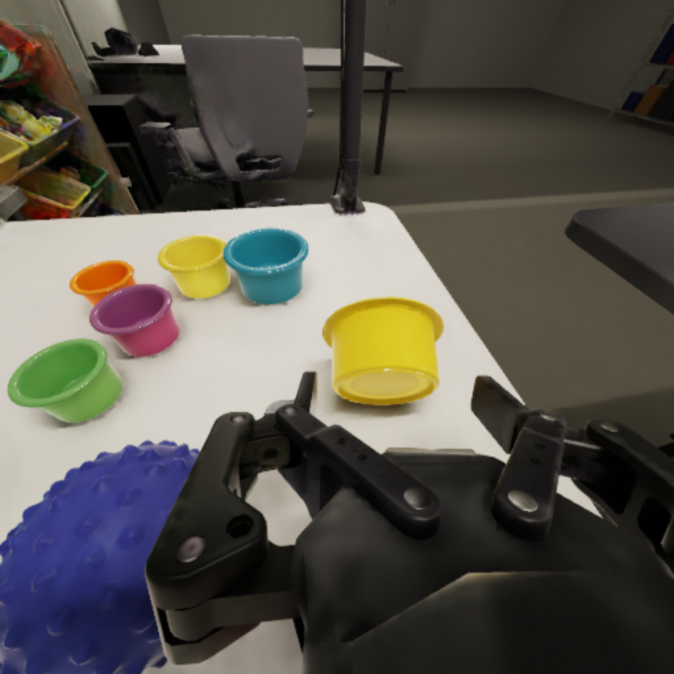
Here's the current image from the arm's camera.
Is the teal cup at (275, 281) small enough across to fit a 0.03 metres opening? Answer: Nope.
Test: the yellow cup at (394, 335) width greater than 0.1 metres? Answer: Nope.
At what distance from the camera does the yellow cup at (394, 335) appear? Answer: 0.171 metres.
